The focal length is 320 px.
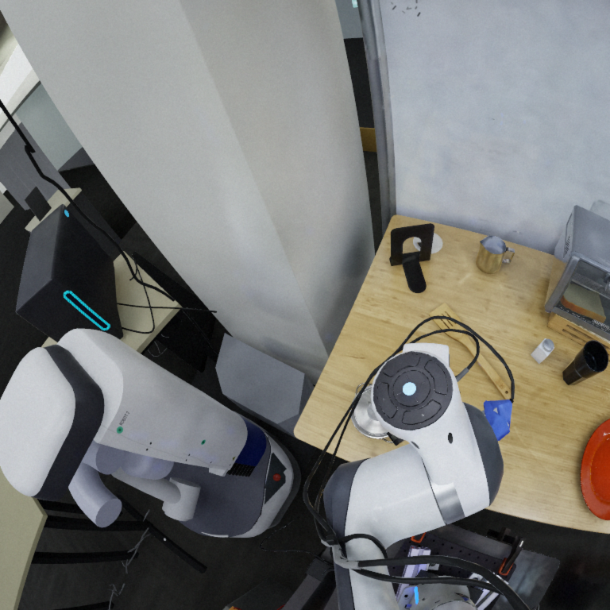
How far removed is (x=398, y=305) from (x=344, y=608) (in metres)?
0.74

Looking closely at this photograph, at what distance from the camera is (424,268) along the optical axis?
2.819ft

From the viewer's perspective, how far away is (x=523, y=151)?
624 millimetres

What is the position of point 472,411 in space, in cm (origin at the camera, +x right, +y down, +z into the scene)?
(15.5, 9.8, 25.5)

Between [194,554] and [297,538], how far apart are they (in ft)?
1.91

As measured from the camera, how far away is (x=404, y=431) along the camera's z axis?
0.23 meters

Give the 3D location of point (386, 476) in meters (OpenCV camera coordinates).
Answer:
(0.074, 0.155, 0.252)

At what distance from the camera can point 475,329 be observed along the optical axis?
728 millimetres

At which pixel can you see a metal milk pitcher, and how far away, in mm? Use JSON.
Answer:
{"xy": [494, 249], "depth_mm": 798}

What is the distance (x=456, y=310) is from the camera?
0.77m

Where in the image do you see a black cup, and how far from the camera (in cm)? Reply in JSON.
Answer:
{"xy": [583, 367], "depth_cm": 49.5}

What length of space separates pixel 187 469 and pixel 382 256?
3.767ft

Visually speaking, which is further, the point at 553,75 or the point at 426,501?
the point at 553,75

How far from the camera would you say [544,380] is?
23.90 inches

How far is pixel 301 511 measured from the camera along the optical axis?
1.28 metres

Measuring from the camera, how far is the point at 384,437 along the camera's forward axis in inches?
23.67

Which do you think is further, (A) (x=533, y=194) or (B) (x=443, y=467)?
(A) (x=533, y=194)

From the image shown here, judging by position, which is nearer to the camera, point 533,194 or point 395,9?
point 395,9

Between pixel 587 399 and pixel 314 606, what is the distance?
759mm

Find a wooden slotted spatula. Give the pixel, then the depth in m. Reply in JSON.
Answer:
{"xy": [499, 387], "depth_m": 0.627}

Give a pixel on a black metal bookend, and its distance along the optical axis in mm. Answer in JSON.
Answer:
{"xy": [422, 255], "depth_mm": 847}
